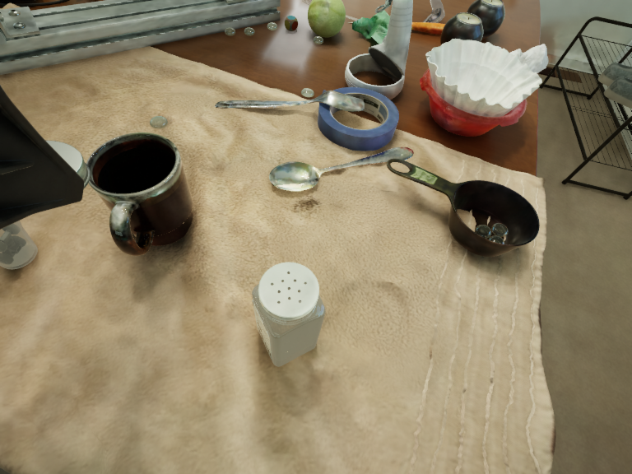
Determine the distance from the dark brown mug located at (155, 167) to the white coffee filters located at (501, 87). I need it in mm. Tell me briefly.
Roughly 476 mm.
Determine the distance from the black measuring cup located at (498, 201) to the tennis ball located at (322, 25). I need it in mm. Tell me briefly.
Roughly 413 mm.
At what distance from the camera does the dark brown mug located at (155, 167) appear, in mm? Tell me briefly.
Maybe 332 mm.
